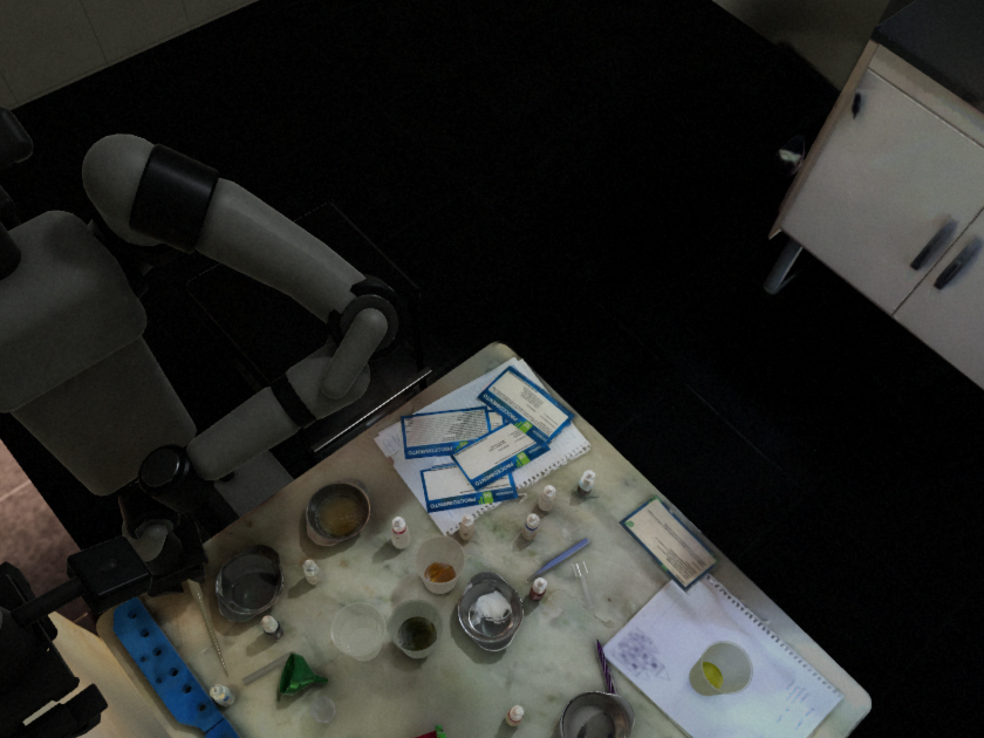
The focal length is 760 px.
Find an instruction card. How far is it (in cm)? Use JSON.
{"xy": [521, 407], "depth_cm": 122.8}
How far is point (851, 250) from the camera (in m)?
2.004
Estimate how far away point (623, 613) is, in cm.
110.1
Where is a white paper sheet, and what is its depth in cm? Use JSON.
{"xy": [767, 716], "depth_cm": 105.2}
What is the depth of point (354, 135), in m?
2.558
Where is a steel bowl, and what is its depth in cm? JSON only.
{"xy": [601, 737], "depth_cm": 102.5}
